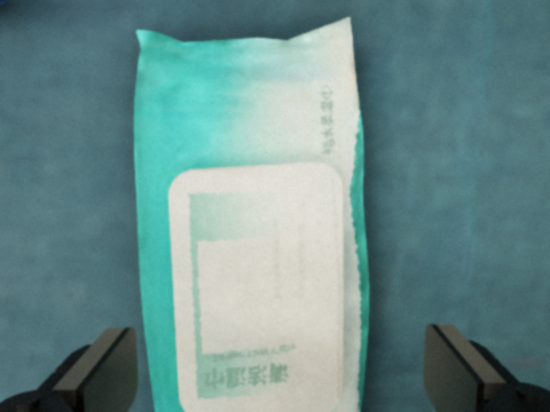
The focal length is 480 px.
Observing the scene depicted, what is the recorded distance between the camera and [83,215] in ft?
0.779

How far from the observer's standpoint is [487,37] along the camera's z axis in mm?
221

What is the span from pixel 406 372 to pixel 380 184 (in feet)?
0.326

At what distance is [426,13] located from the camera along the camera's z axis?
0.220 meters

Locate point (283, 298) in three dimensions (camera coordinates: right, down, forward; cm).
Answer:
(0.4, 3.8, 19.7)

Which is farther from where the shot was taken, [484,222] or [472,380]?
[484,222]

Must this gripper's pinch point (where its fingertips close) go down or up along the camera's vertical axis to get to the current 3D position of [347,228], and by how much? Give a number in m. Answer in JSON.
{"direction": "up", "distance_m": 0.034}

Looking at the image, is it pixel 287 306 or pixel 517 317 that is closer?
pixel 287 306

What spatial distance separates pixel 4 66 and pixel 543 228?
0.270m

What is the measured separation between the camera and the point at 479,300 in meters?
0.239

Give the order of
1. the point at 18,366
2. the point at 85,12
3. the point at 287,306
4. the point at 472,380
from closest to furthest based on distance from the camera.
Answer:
the point at 472,380 < the point at 287,306 < the point at 85,12 < the point at 18,366

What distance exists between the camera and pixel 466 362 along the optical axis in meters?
0.113

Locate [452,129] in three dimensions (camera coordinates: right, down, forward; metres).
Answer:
(0.086, -0.037, 0.227)

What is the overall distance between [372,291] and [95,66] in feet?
0.562

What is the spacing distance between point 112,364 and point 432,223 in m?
0.166

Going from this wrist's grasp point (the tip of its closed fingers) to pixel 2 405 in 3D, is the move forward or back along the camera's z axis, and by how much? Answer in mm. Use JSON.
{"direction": "back", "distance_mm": 51}

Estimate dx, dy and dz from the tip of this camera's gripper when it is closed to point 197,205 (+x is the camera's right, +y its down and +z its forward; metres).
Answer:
(-0.033, -0.044, 0.044)

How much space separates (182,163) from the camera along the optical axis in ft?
0.645

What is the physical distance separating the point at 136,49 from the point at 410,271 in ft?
0.557

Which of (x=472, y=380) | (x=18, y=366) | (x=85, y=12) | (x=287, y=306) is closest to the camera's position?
(x=472, y=380)

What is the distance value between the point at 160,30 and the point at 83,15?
3.6 centimetres

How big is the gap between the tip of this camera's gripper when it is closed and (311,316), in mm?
51

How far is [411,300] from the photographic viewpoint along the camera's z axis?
24.0cm

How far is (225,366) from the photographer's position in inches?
7.93

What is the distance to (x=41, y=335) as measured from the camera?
246 millimetres

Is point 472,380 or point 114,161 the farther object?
point 114,161

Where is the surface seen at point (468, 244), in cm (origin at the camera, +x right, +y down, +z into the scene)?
(9.7, 1.9, 23.5)
